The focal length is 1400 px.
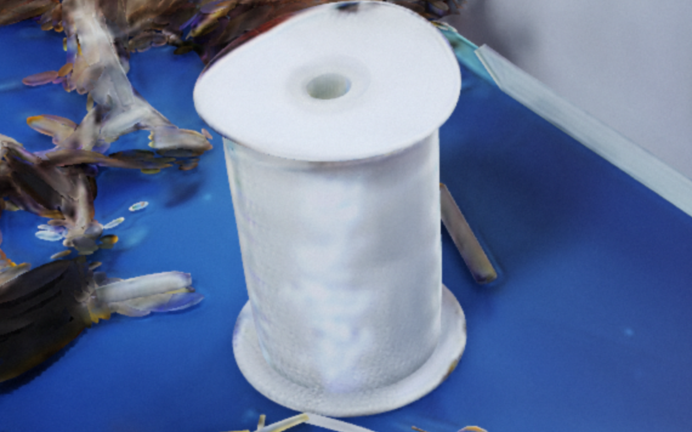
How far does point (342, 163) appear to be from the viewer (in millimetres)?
469

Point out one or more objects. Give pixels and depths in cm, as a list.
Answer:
- white ribbon spool (310, 175): 47.3 cm
- small wooden stick (463, 237): 60.3 cm
- black plume-like tuft (39, 333): 56.9 cm

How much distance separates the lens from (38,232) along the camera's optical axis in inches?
24.89

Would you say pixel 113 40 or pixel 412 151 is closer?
pixel 412 151

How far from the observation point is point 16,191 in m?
0.645

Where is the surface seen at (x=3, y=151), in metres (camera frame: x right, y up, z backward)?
(-0.156, 0.030, -0.638)

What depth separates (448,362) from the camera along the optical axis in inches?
21.49

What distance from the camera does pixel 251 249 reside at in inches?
20.16

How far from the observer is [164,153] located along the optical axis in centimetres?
67.1

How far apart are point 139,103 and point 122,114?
1.2 cm

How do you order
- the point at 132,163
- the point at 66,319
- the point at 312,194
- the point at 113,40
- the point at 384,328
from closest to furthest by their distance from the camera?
the point at 312,194 < the point at 384,328 < the point at 66,319 < the point at 132,163 < the point at 113,40

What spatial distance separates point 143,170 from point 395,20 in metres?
0.195

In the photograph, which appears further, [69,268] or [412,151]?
[69,268]

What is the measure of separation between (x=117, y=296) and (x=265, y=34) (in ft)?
0.449

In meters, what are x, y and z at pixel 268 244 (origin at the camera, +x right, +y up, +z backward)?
(-0.028, -0.010, -0.501)

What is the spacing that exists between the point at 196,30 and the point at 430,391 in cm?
25.0

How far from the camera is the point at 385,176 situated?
0.478m

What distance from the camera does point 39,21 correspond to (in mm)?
786
